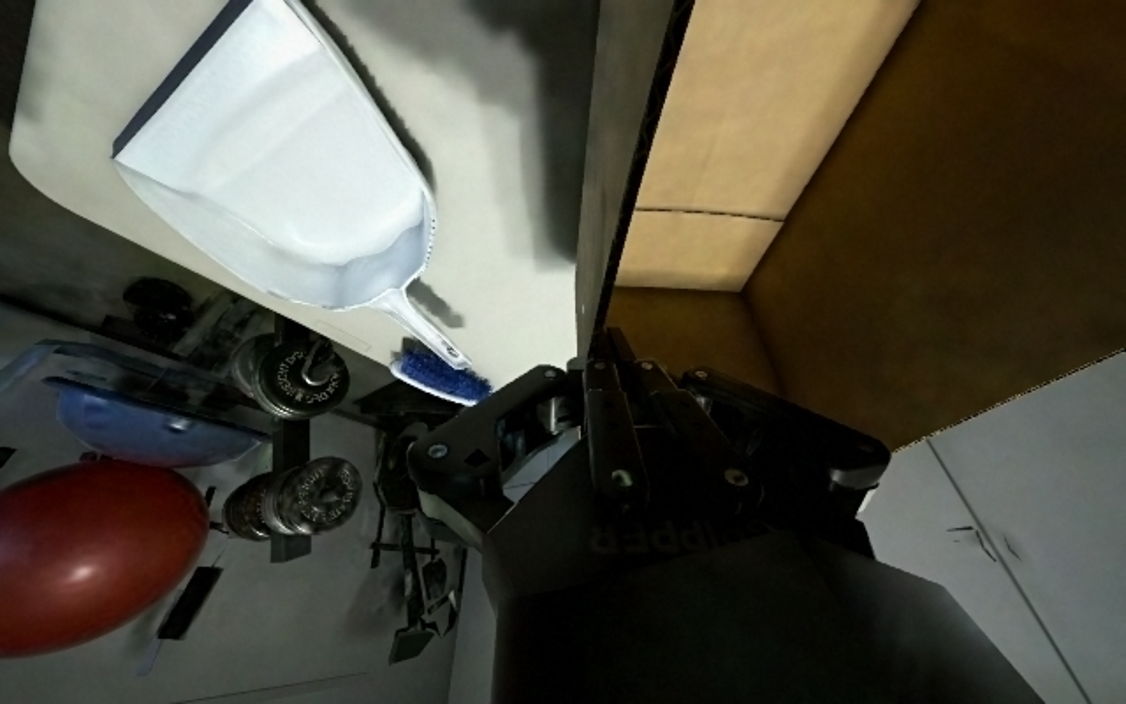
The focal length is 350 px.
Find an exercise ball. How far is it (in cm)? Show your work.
Location: (95, 530)
Opposite edges: (104, 459), (104, 635)
Apparent size = 635 - 459 = 176 px
Physical size ≈ 53.8 cm
Depth = focal length * physical size / apparent size = 350 * 53.8 / 176 = 107.0 cm
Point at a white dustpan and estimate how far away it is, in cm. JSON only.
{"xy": [296, 192], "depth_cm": 32.9}
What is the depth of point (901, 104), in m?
0.22
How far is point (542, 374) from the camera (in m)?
0.12
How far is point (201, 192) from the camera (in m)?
0.33
